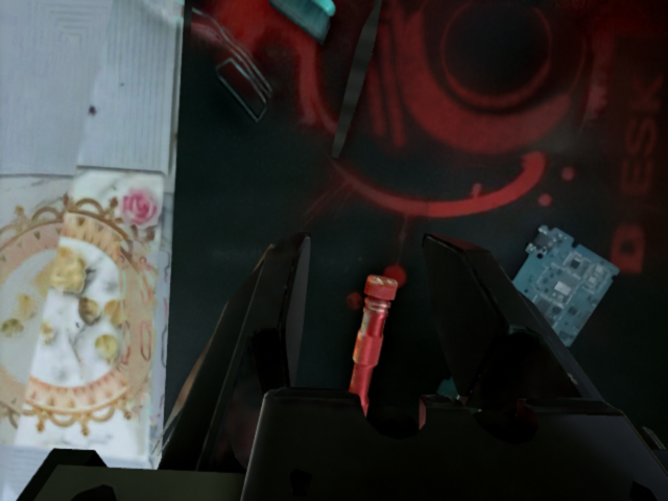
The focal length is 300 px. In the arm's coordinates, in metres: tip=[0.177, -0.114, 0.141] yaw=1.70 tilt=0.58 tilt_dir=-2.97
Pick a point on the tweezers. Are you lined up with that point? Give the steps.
Tweezers: pixel (359, 60)
Spot straight below the gripper: (363, 238)
Error right in the picture ≈ -0.004 m
Error up in the picture ≈ 0.090 m
Picture right, in the arm's axes = (cos(yaw), sin(yaw)) = (cos(1.70), sin(1.70)) = (-0.129, 0.992)
Picture up, in the arm's axes = (-sin(yaw), cos(yaw)) = (-0.992, -0.129)
Move = error right · picture right + error up · picture up = -0.004 · (-0.129, 0.992) + 0.090 · (-0.992, -0.129) = (-0.089, -0.016) m
Goal = tip + move = (0.177, -0.114) + (-0.089, -0.016) = (0.088, -0.130) m
Distance to move = √((-0.089)² + (-0.016)²) = 0.090 m
Lined up (within 0.02 m)? 0.090 ≥ 0.02, so no
